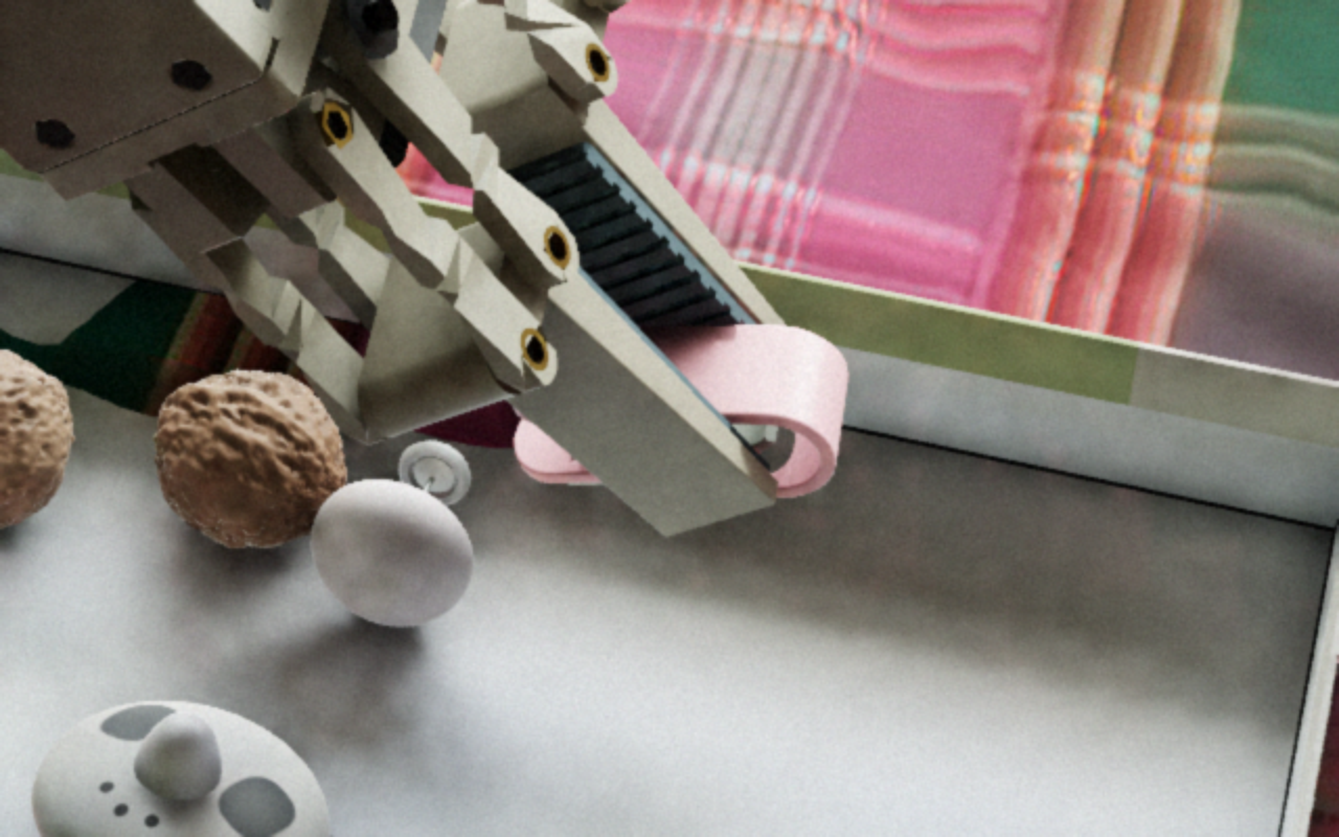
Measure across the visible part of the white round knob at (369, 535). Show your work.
Physical size: about 2.5 cm
Edges: (312, 537), (466, 533)
Size in the image = sqrt((466 - 312)^2 + (537 - 533)^2) = 154 px
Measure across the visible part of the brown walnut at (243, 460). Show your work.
Physical size: about 3.0 cm
Edges: (157, 475), (343, 444)
Size in the image = sqrt((343 - 157)^2 + (475 - 444)^2) = 189 px
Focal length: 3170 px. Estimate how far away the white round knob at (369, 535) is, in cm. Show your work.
Distance from the camera = focal length * physical size / size in the image = 3170 * 2.5 / 154 = 51.5 cm
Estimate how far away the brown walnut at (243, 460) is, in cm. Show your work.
Distance from the camera = focal length * physical size / size in the image = 3170 * 3.0 / 189 = 50.3 cm
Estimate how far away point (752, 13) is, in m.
0.593
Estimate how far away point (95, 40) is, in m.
0.380
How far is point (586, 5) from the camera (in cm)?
46.5
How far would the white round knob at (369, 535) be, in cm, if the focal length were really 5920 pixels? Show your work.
Distance from the camera = focal length * physical size / size in the image = 5920 * 2.5 / 154 = 96.1 cm
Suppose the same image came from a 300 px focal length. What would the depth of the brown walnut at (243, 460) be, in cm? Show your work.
Distance from the camera = focal length * physical size / size in the image = 300 * 3.0 / 189 = 4.8 cm
